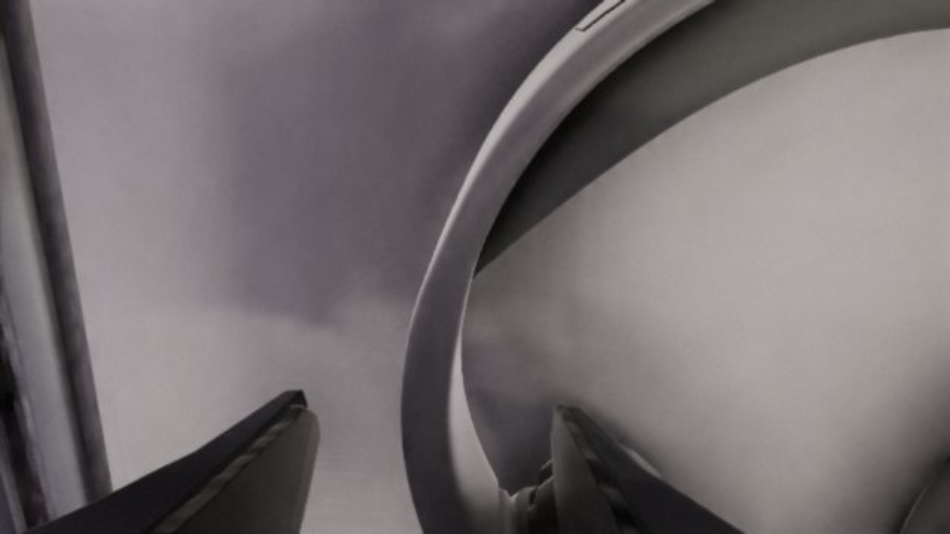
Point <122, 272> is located 7.5 cm from the end effector's fingertips.
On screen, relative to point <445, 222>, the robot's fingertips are lower.
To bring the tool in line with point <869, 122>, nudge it right.
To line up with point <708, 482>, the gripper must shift right.
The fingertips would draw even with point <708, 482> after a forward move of 1.3 cm.
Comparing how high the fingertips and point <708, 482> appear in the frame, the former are higher.
